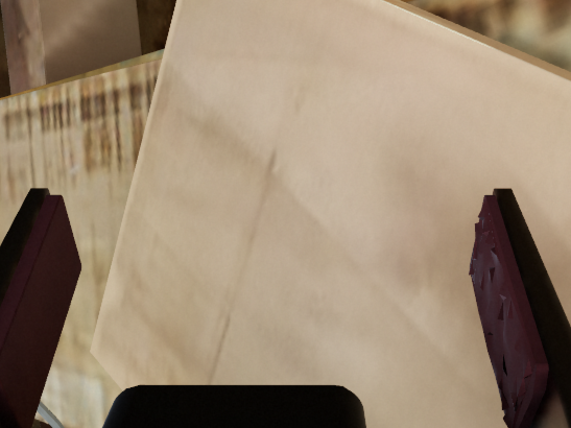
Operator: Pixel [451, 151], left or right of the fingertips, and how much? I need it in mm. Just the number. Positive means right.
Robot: +49
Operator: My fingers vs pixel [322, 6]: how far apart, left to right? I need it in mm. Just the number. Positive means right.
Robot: +13
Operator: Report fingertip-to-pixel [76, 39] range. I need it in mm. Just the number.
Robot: 369
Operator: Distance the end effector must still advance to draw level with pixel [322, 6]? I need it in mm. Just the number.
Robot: 109
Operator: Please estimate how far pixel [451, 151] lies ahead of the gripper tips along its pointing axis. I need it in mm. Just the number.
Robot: 55
